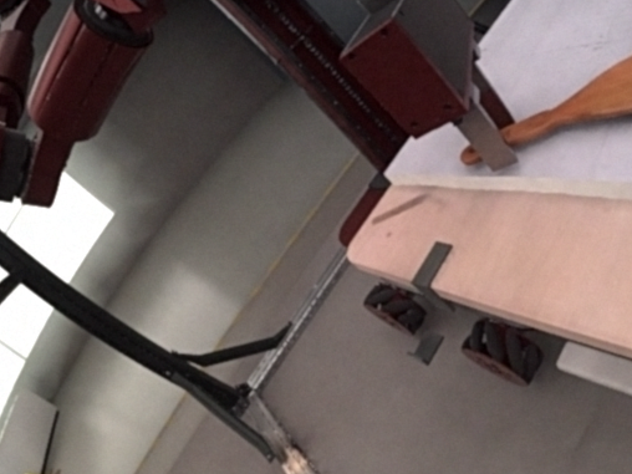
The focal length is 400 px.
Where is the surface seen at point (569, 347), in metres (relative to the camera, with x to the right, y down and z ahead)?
(0.501, 0.223, 0.664)

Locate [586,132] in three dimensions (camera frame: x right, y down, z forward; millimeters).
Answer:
(209, -84, 256)

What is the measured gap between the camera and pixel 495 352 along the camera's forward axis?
2.279 feet

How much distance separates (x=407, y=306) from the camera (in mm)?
1016

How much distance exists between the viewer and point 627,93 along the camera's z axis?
220 millimetres

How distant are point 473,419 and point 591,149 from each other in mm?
777

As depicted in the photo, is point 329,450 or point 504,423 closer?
point 504,423

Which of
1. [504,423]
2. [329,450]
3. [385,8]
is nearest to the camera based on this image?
[385,8]

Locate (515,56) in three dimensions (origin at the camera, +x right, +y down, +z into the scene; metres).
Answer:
(0.232, -0.219, 0.402)

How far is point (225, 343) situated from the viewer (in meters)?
2.005

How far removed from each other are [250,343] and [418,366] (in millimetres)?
724

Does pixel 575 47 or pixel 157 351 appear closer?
pixel 575 47

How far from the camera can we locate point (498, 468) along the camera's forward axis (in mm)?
693

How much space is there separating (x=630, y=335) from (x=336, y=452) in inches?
41.73

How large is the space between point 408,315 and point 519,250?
2.573ft

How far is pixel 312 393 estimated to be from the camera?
50.79 inches

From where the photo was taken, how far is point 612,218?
0.217 m

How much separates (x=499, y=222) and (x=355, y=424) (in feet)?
3.132

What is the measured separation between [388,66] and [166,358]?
1345mm

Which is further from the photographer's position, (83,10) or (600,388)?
(600,388)

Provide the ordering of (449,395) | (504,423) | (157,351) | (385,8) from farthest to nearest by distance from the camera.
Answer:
1. (157,351)
2. (449,395)
3. (504,423)
4. (385,8)

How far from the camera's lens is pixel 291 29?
81.0cm

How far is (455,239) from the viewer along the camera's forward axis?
12.74 inches
